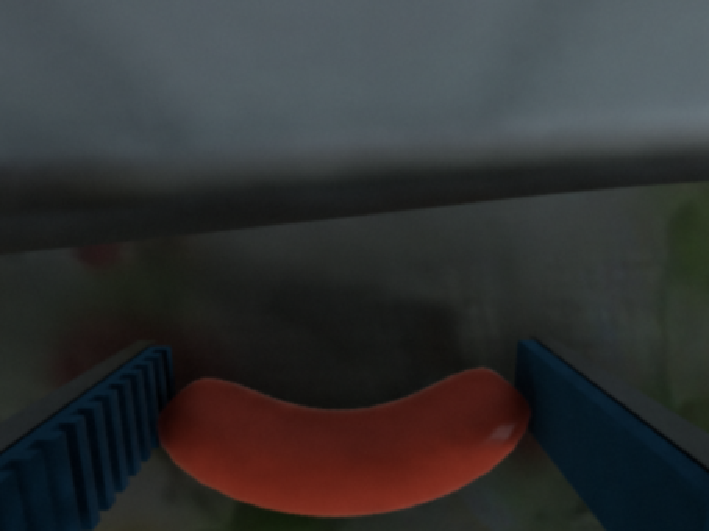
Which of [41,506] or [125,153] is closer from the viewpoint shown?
[41,506]

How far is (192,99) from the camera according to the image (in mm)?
96

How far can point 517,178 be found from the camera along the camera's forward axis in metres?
0.145

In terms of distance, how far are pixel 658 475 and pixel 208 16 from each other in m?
0.092

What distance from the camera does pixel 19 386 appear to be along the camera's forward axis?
9.8cm

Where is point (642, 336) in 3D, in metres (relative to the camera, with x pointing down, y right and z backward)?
(0.017, 0.070, -0.102)

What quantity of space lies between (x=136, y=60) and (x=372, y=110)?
0.049 meters

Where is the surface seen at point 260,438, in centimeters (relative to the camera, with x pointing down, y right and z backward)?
(3.0, -1.6, -7.3)

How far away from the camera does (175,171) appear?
0.405 feet

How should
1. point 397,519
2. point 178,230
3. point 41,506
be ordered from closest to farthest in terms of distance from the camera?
point 41,506 → point 397,519 → point 178,230

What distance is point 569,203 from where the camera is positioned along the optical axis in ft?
0.342

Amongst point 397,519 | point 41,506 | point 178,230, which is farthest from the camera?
point 178,230

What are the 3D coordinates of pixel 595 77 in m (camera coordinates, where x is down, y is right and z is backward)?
(-0.041, 0.054, -0.098)

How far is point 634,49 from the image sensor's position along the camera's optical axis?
91mm

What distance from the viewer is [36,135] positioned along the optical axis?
4.07 inches

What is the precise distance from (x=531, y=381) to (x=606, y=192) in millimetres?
55

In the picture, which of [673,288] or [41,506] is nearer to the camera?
[41,506]

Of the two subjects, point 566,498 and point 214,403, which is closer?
point 214,403

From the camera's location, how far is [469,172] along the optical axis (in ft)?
0.453

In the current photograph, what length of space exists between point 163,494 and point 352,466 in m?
0.054

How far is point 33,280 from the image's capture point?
0.099 metres
